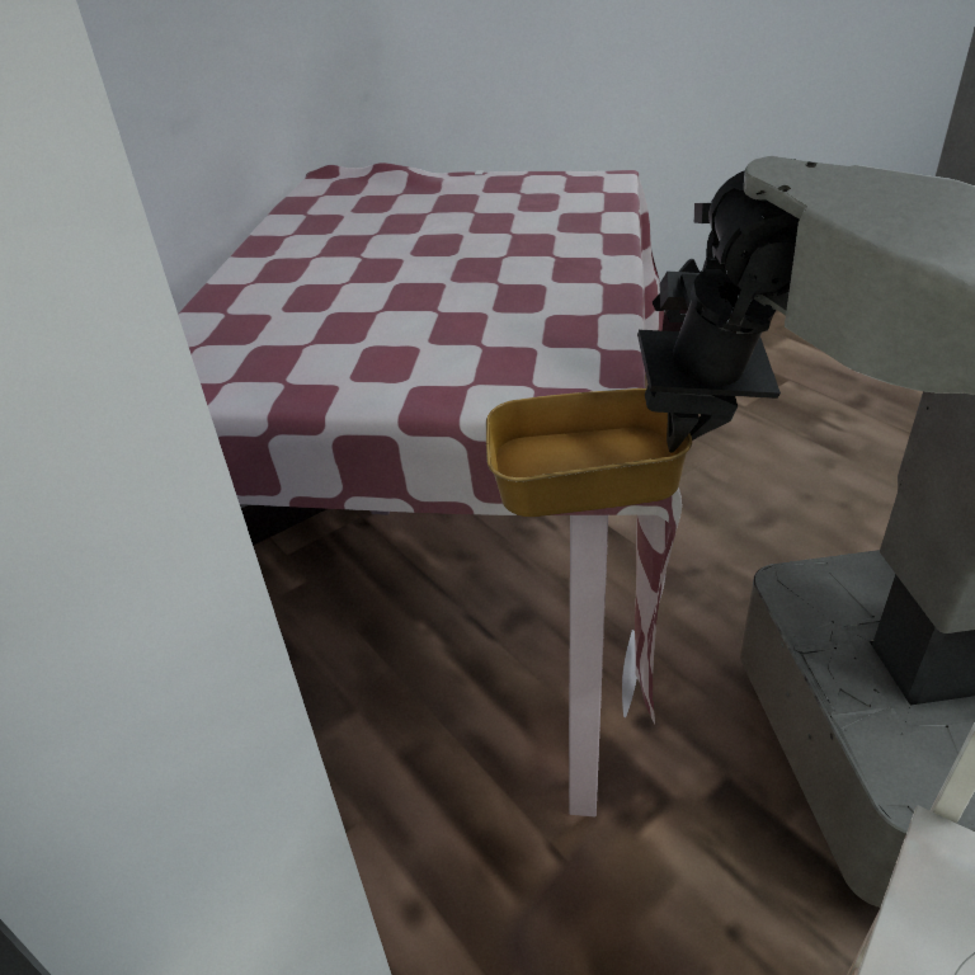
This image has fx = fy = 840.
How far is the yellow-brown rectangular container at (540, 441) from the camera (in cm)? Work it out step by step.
Physical span ≈ 17.2 cm
Opposite edges: (487, 462), (691, 438)
Apparent span = √((691 - 487)² + (462 - 438)²) = 205 px
Depth = focal length · physical span / apparent span = 840 · 17.2 / 205 = 70.5 cm
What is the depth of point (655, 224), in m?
2.293
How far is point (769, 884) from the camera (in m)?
1.243
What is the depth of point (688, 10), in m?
2.017
